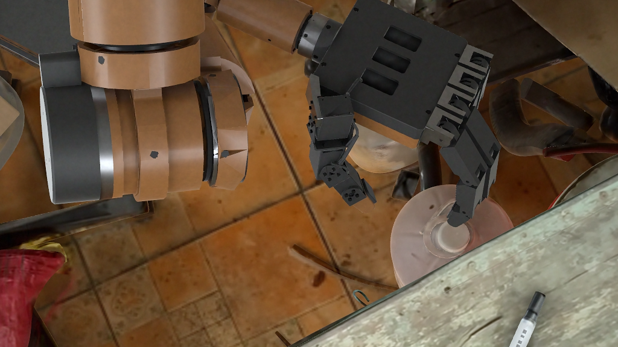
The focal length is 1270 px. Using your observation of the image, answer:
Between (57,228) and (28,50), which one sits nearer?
(28,50)

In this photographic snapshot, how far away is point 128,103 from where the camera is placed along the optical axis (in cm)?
100.7

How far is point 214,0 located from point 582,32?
2.278ft

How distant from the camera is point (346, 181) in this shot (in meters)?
1.250

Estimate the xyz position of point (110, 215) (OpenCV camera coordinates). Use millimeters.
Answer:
(-332, 71, 2129)

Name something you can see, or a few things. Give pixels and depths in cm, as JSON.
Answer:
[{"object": "thin brown strip", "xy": [305, 253], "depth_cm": 214.0}]

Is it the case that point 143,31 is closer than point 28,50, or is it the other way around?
point 143,31

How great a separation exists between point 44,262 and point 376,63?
0.948 meters

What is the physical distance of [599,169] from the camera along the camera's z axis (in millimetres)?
1627

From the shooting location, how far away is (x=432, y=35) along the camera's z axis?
125.5 cm

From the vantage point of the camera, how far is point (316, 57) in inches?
48.92

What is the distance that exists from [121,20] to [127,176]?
127 mm

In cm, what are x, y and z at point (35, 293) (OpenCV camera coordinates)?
(-42.5, 18.7, 198.3)

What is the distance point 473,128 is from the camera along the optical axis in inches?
48.16

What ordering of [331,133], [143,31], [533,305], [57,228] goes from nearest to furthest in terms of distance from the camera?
[143,31], [331,133], [533,305], [57,228]

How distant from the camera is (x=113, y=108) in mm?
999

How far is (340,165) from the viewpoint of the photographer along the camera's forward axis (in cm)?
121.8

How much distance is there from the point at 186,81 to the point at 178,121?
1.28 inches
